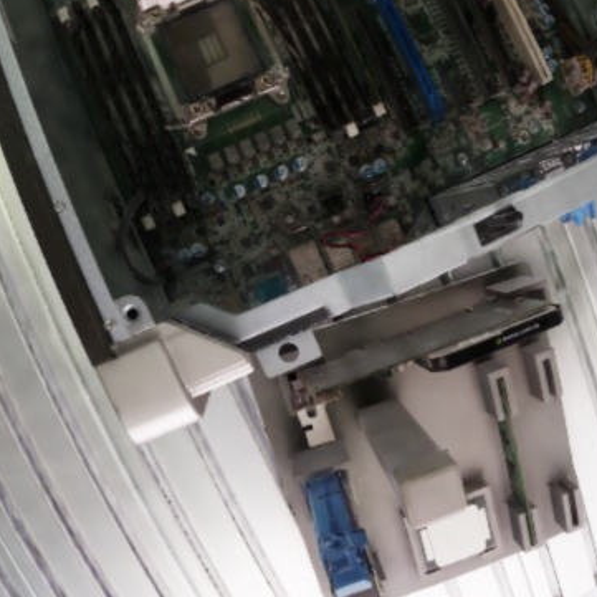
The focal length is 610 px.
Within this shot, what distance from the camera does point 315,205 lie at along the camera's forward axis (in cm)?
37.5

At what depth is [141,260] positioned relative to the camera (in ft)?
1.157

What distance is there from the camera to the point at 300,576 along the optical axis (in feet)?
1.393

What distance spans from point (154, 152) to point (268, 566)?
310 millimetres

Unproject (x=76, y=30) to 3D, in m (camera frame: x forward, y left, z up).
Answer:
(0.347, 0.142, 0.171)

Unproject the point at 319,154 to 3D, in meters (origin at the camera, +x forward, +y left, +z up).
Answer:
(0.372, -0.014, 0.089)

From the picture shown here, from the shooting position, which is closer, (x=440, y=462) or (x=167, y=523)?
(x=440, y=462)

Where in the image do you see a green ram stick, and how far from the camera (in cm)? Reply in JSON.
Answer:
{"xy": [520, 498], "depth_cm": 40.4}

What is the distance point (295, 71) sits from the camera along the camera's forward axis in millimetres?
365

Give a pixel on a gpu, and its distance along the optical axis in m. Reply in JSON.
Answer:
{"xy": [440, 353], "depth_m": 0.328}

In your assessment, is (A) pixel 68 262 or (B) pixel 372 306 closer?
(A) pixel 68 262

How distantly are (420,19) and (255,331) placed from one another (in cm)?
25.2

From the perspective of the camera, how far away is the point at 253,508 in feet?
1.368

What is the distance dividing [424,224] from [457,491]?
17.7 cm

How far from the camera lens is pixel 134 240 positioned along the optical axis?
36.3cm

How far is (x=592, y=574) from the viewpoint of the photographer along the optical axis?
1.459ft

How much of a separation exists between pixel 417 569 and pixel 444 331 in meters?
0.185

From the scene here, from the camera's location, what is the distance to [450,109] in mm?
375

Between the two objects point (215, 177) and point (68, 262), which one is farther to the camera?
point (215, 177)
